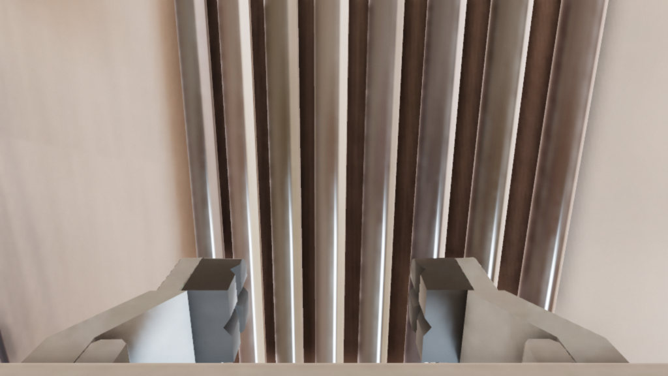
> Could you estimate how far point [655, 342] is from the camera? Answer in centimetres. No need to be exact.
12 centimetres
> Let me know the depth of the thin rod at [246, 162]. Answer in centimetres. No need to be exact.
14 centimetres
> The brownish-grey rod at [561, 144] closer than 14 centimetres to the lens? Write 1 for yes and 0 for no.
1
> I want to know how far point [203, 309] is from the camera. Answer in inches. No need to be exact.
3 inches
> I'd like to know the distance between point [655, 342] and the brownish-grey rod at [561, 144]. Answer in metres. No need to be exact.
0.07 metres
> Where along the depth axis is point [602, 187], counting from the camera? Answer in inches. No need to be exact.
4 inches
